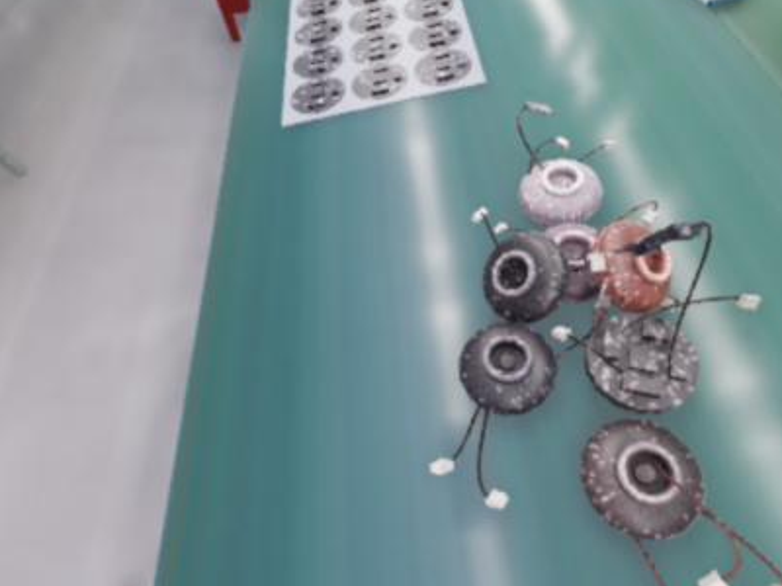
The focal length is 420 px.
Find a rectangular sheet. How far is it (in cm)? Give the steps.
Location: (415, 20)
Edge pixels: (287, 53), (463, 11)
Size in the image = √((463 - 287)² + (53 - 11)²) = 181 px
Physical size ≈ 14.3 cm
Depth = focal length × physical size / size in the image = 420 × 14.3 / 181 = 33.2 cm
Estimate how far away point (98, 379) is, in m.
1.121
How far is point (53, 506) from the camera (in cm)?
97.5
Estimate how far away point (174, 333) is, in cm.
115.8
